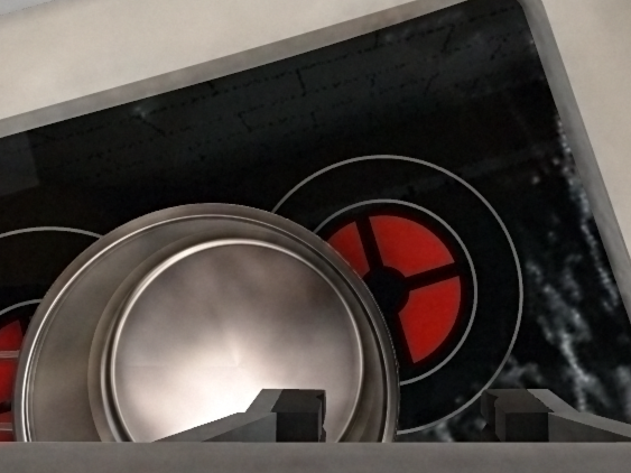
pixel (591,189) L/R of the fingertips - Right.
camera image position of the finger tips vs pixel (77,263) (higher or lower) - Lower.
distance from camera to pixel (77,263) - 4 in.
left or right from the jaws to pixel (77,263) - Left.
